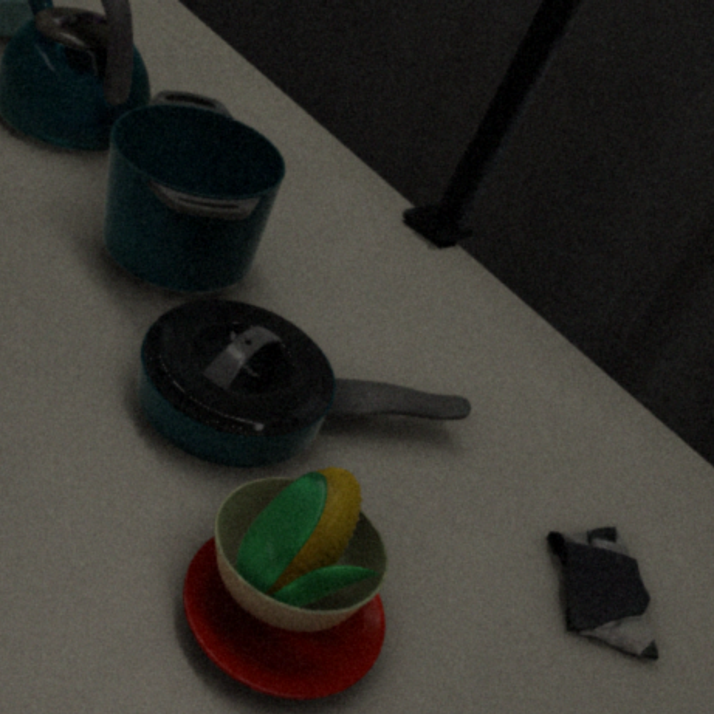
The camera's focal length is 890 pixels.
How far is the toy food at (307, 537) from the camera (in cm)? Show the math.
Real span ~ 6.0 cm
Edge pixels: (237, 567), (359, 517)
Apparent span = sqrt((359 - 237)**2 + (567 - 517)**2) = 132 px
Depth = focal length * real span / apparent span = 890 * 6.0 / 132 = 40.5 cm
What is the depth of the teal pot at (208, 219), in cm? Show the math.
Real span ~ 10.6 cm
Edge pixels: (108, 165), (267, 221)
Apparent span = sqrt((267 - 108)**2 + (221 - 165)**2) = 169 px
Depth = focal length * real span / apparent span = 890 * 10.6 / 169 = 55.8 cm
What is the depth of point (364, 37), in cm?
139.2
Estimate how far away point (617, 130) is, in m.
1.131
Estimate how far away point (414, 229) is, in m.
0.732
